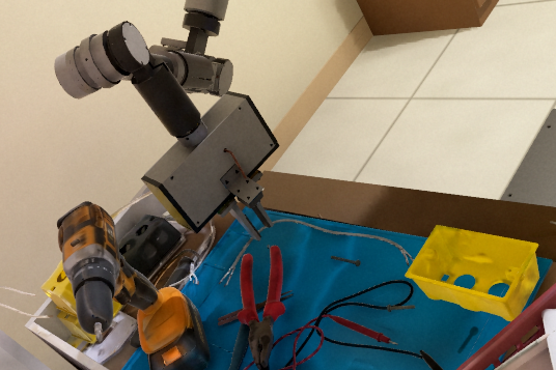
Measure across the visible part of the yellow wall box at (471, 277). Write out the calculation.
Actual size ≈ 7.7 cm
Endpoints: (463, 307), (484, 233)
Size in the image = √((484 - 463)² + (307 - 233)²) = 77 px
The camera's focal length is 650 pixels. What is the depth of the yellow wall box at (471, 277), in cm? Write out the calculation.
Depth = focal length · actual size / size in the image = 650 · 7.7 / 77 = 65.0 cm
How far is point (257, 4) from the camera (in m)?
2.429
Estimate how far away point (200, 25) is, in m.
0.998
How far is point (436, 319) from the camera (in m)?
0.662
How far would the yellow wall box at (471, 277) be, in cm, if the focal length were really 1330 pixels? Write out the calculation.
Depth = focal length · actual size / size in the image = 1330 · 7.7 / 77 = 133.0 cm
